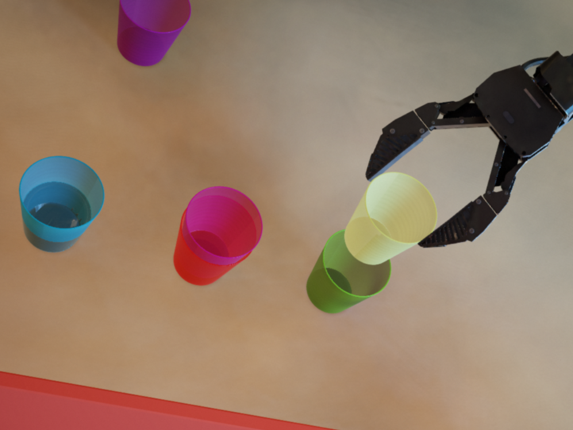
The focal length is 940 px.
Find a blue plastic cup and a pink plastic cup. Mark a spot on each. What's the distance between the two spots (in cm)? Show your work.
Blue plastic cup: at (55, 208), depth ~ 90.8 cm
Pink plastic cup: at (234, 219), depth ~ 95.5 cm
Gap in the image plane ~ 16.8 cm
Depth gap = 95.5 - 90.8 = 4.7 cm
Total distance = sqrt(gap in the image plane**2 + depth gap**2) = sqrt(16.8**2 + 4.7**2) = 17.4 cm
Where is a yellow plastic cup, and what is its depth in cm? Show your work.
Pixel: (402, 205)
Edges: (347, 247), (426, 188)
Span in pixels = sqrt((426 - 347)**2 + (247 - 188)**2) = 99 px
Real span ~ 10.0 cm
Depth = focal length * real span / span in pixels = 940 * 10.0 / 99 = 94.9 cm
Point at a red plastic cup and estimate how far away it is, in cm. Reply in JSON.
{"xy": [191, 264], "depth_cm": 92.3}
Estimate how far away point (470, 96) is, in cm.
87.6
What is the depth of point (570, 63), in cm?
83.5
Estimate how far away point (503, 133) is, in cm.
85.2
